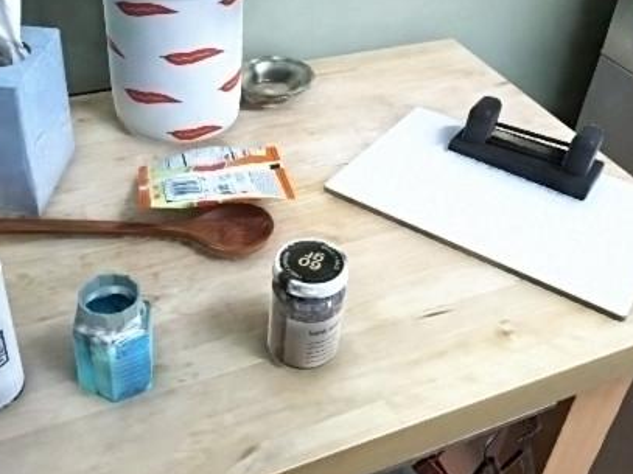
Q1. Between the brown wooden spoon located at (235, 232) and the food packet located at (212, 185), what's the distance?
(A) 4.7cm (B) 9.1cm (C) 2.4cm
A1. A

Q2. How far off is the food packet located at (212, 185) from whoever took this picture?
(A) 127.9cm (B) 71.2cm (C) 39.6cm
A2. B

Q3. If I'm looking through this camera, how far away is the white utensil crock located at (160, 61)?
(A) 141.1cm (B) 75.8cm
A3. B

